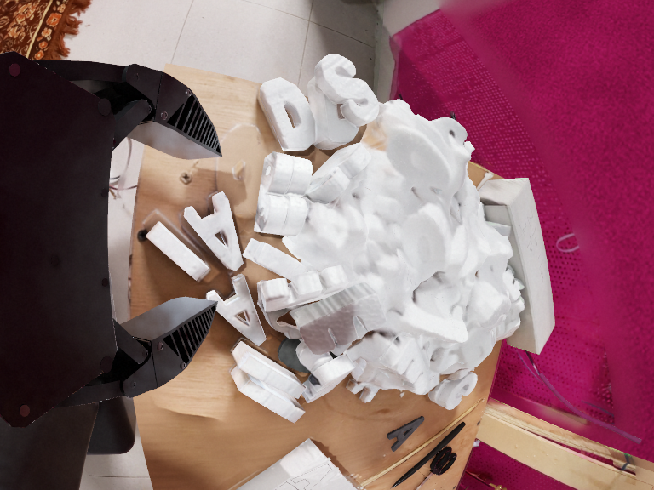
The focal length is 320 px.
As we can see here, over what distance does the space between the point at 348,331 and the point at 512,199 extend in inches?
9.54

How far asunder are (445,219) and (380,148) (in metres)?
0.084

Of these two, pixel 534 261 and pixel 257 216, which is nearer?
pixel 257 216

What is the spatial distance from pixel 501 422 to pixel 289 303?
0.445m

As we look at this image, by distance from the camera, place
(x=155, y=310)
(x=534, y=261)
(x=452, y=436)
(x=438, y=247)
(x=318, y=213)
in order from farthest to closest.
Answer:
(x=452, y=436), (x=534, y=261), (x=438, y=247), (x=318, y=213), (x=155, y=310)

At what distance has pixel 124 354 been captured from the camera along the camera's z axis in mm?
94

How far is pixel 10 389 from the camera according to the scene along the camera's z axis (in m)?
0.037

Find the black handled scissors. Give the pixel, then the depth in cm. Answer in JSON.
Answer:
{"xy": [435, 466], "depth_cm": 38.8}

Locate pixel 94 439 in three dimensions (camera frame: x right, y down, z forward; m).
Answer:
(-0.534, 0.446, 0.484)

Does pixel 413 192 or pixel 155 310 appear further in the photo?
pixel 413 192

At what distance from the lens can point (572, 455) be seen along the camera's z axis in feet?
0.931

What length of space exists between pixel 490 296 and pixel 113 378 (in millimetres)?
309

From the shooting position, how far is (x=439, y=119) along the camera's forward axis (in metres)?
0.267

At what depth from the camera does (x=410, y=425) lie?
349mm

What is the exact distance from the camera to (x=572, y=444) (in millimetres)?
292

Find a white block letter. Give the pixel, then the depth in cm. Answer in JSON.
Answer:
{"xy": [209, 227], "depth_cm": 21.5}

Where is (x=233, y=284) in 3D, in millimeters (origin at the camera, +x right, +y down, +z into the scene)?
(-72, 31, 236)

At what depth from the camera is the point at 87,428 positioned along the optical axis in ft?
1.278

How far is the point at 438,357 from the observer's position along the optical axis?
29.3 centimetres
